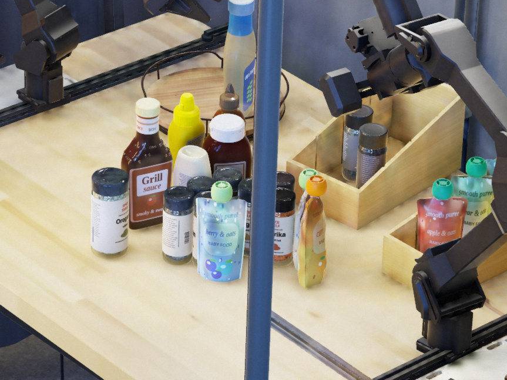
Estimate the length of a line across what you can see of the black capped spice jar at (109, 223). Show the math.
Physical size ≈ 5.5 cm
Opposite edges: (91, 223), (128, 224)
Size in the image = √((128 - 91)² + (224 - 223)²) = 37 px
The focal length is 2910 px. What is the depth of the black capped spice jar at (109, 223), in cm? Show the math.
Distance from the camera = focal length × physical size / size in the image = 2910 × 5.5 / 37 = 432.6 cm
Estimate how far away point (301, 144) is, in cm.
463.7
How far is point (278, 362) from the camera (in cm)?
407.6
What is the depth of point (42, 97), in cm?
465.3
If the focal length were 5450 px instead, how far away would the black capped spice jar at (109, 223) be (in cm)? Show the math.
Distance from the camera = focal length × physical size / size in the image = 5450 × 5.5 / 37 = 810.1 cm
